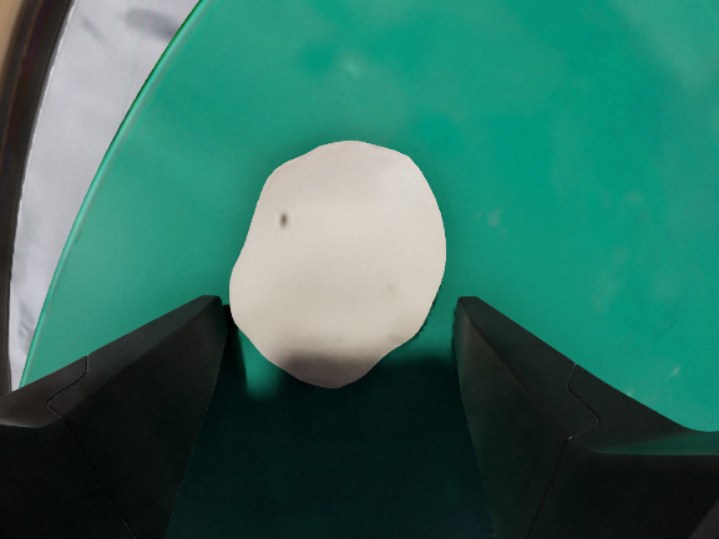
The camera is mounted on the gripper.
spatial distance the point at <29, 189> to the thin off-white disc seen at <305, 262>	3.2 inches.
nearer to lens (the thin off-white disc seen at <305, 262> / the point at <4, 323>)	The thin off-white disc seen at <305, 262>.
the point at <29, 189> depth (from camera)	3.8 inches.
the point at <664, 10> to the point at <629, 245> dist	2.2 inches.
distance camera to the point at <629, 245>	3.7 inches.
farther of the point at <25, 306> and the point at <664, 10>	The point at <25, 306>.
